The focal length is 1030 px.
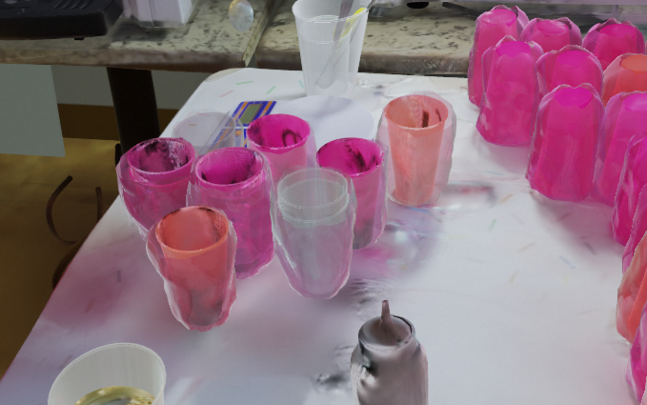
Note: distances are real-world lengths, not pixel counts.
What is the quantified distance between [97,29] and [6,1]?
16.5 cm

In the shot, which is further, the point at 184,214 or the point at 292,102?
the point at 292,102

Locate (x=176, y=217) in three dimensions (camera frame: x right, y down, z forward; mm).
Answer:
(-152, 16, 1059)

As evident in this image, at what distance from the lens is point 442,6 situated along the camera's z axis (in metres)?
1.61

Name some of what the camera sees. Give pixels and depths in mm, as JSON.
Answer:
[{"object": "pink cup", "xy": [173, 164], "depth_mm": 1159}, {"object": "flat black box", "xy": [15, 28], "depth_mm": 1525}, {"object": "orange cup", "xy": [196, 275], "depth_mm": 1013}, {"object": "wrapped cup", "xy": [509, 109], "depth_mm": 1295}]

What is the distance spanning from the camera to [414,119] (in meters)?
1.23

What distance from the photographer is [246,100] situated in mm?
1434

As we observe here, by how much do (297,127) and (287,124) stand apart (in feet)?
0.05

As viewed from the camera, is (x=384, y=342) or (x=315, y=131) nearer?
(x=384, y=342)

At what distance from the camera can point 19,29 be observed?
152.6 centimetres

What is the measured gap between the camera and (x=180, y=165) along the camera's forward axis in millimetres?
1156

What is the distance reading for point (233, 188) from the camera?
106.6cm

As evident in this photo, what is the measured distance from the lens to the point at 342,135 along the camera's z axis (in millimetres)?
1307

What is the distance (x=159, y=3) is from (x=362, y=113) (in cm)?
40.7

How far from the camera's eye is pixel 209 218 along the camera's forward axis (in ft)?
3.49

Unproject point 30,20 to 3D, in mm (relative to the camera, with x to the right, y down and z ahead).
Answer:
(-435, -271, 1515)

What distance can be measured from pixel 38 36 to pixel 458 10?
0.64 meters

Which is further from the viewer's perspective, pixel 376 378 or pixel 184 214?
pixel 184 214
